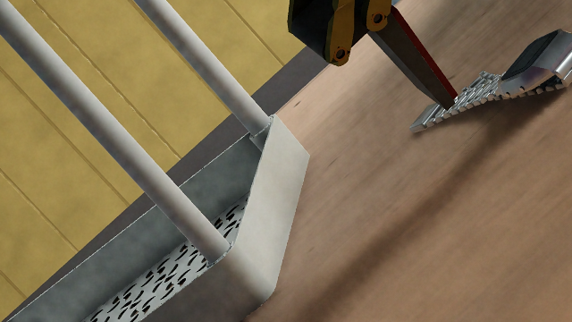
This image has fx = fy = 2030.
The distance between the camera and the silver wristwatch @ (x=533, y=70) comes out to 0.824 m.
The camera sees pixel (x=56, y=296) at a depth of 1.086 m.
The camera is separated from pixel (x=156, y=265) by 1.066 m.
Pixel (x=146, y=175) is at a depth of 0.874 m.
